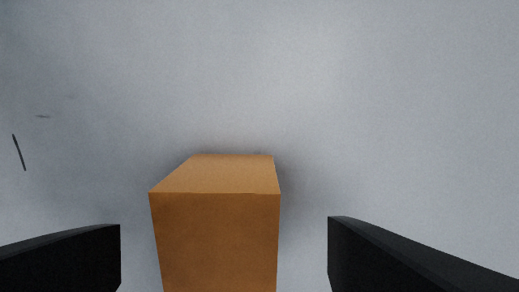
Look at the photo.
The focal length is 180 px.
need to line the fingers up with pixel column 34, row 79, which way, left or right? Use a full sentence.
Aligning the TCP with pixel column 34, row 79 requires a shift to the left.
lateral offset of pixel column 32, row 62 from the gripper fingers? Use a full sentence.
The left/right displacement of pixel column 32, row 62 relative to the tool tip is 9.2 centimeters left.
How far in the gripper's pointing direction does pixel column 32, row 62 lie beyond the fingertips? Use a full sentence.
Moving straight along its axis, the tool tip reaches the level of pixel column 32, row 62 after 2.2 centimeters.
How far is pixel column 150, row 259 from the end of the gripper fingers? Use a full sentence.
Pixel column 150, row 259 is located 8.0 centimeters from the end effector's fingertips.
